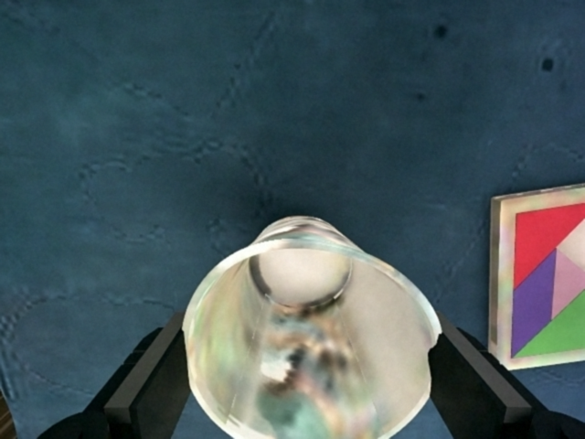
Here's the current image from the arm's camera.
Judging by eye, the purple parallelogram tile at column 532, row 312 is 17 cm from the camera.
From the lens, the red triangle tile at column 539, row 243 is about 16 cm away.
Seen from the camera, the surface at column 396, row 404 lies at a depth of 9 cm.
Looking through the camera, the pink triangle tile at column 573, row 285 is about 16 cm away.
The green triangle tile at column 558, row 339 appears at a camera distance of 17 cm.
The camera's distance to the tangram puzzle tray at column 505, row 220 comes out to 15 cm.
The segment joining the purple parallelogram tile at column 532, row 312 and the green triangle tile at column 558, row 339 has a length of 3 cm.
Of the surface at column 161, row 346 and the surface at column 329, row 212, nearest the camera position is the surface at column 161, row 346.
